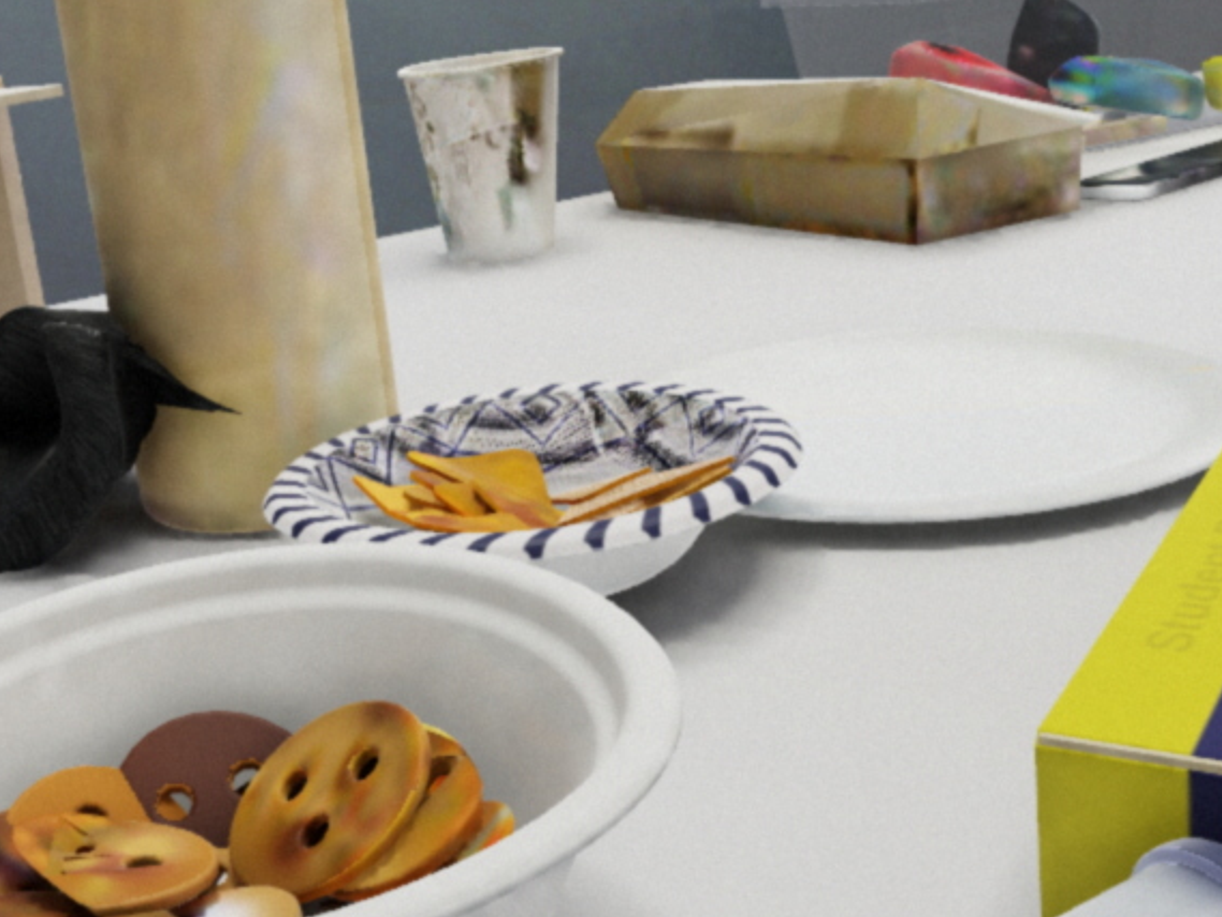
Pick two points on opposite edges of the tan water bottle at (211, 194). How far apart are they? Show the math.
True span ≈ 8.7 cm
Opposite edges: (92, 215), (366, 169)
Span in the image = √((366 - 92)² + (215 - 169)²) = 278 px
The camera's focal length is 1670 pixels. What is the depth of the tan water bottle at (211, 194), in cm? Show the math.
Distance = focal length × true span / span in the image = 1670 × 8.7 / 278 = 52.3 cm
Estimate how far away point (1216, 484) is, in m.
0.337
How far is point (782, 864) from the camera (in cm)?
30.8
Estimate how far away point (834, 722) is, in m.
0.358
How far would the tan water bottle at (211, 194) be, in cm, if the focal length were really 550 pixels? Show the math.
Distance = focal length × true span / span in the image = 550 × 8.7 / 278 = 17.2 cm
